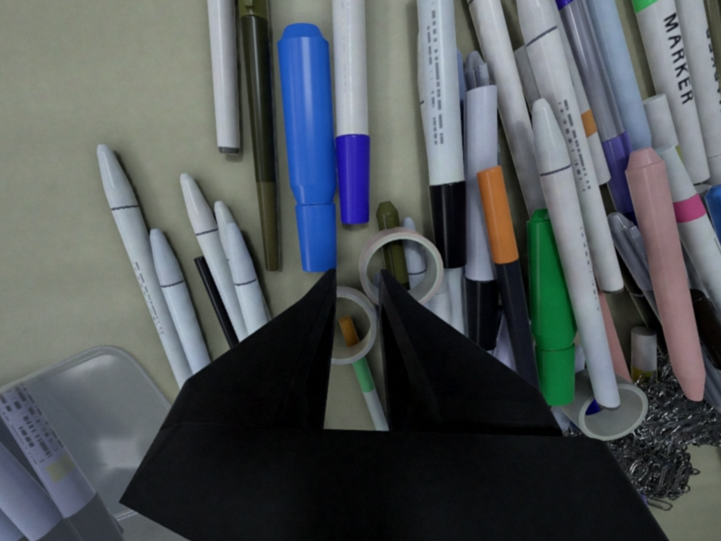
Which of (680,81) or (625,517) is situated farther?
(680,81)

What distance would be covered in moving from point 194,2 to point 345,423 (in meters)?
0.264

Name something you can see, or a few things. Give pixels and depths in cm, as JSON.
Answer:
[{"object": "tape roll", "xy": [433, 259], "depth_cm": 14.3}, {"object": "green highlighter", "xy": [549, 315], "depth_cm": 15.9}, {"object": "white pen", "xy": [563, 216], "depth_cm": 13.5}]

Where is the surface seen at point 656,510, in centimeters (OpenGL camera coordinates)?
(25.4, -20.6, -25.9)

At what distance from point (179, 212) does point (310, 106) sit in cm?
9.6

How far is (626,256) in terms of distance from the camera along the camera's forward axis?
16.2 centimetres

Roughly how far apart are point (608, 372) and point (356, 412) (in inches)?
6.02

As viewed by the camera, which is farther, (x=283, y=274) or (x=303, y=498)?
(x=283, y=274)

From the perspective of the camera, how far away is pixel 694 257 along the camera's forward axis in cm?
16.0

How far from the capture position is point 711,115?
5.82 inches

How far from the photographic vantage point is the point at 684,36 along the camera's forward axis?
0.138 m

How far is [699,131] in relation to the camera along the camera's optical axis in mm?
150

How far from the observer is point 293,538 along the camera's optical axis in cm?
3.6

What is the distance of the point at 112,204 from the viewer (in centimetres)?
13.7

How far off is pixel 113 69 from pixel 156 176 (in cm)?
5.3

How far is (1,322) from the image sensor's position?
164mm

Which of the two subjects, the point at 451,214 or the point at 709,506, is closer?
the point at 451,214

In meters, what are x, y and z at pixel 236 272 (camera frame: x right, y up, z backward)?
(-0.067, -0.001, -0.142)
